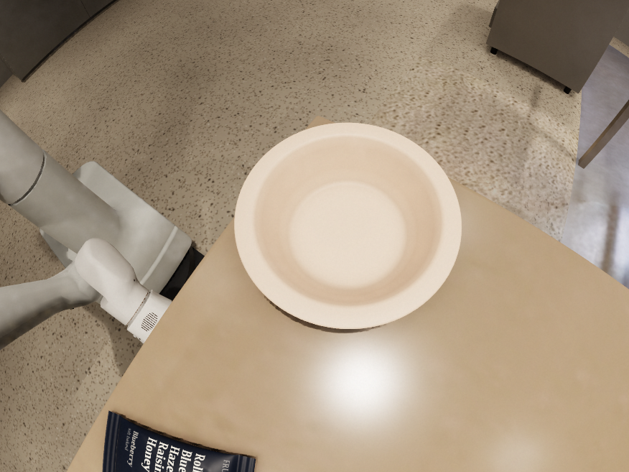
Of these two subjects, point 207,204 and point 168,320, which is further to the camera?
point 207,204

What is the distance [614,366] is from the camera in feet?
0.635

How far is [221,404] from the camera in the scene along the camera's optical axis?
0.215m

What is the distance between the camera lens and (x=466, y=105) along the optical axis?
1.447 m

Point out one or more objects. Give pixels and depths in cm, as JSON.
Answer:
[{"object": "bowl", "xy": [313, 238], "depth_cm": 25.8}]

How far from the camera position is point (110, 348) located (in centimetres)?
109.8

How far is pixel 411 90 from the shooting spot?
1.497 meters

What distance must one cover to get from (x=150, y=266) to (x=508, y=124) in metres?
1.669

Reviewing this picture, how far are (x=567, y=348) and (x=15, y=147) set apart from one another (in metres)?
0.892

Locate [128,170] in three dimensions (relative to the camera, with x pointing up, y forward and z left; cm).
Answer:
(31.1, 142.7, 90.5)

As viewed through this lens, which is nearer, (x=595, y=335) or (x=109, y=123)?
(x=595, y=335)

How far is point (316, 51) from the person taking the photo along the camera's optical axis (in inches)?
65.48

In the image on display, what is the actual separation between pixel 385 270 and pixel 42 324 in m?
1.635

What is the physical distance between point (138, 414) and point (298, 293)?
0.167 meters

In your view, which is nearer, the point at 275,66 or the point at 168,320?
the point at 168,320

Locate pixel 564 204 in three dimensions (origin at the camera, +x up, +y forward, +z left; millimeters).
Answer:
(135, 1204, -1120)

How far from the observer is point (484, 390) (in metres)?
0.205

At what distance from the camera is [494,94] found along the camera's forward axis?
147.4 centimetres
